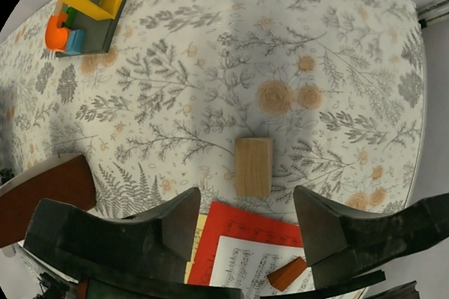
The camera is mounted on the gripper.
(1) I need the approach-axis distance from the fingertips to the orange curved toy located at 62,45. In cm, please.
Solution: approximately 13 centimeters
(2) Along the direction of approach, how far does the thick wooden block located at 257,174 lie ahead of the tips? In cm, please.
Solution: approximately 4 centimeters
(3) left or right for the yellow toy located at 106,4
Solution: left
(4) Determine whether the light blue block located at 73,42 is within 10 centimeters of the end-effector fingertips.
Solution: no
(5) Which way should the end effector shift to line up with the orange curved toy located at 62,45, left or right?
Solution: left
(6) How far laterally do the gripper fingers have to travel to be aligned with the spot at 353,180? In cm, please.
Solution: right 14 centimeters
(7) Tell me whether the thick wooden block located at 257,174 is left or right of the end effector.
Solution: right
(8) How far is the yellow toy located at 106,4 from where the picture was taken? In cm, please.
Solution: approximately 15 centimeters
